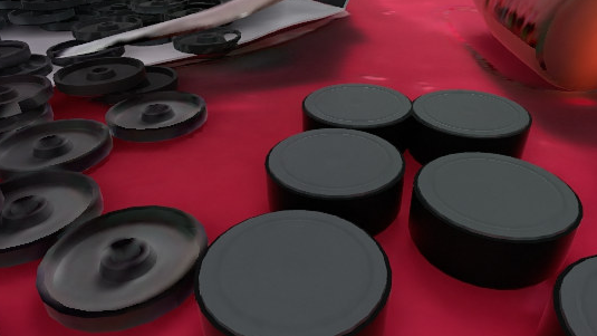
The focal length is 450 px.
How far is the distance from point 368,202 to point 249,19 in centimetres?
21.2

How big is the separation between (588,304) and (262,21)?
233mm

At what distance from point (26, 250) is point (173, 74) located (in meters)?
0.110

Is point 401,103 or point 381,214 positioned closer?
point 381,214

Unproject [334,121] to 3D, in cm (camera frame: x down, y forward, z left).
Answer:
(-1.3, 12.9, -1.0)

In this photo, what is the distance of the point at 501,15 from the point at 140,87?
6.16 inches

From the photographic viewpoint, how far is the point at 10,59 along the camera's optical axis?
0.193 m

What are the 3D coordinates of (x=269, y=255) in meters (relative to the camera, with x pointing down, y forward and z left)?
(0.016, 0.082, 0.005)

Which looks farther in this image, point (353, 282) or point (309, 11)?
point (309, 11)

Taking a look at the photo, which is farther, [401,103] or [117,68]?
[117,68]

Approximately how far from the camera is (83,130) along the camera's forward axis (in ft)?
0.504

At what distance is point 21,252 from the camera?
0.099 m

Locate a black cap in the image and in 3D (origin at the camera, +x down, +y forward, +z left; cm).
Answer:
(309, 293), at (2.1, 7.3, -0.2)

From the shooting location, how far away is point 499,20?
7.78 inches

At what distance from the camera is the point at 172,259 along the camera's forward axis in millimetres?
97

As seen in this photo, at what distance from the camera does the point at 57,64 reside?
208 millimetres

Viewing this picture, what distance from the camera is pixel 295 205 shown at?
0.331 feet

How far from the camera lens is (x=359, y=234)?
0.280 ft
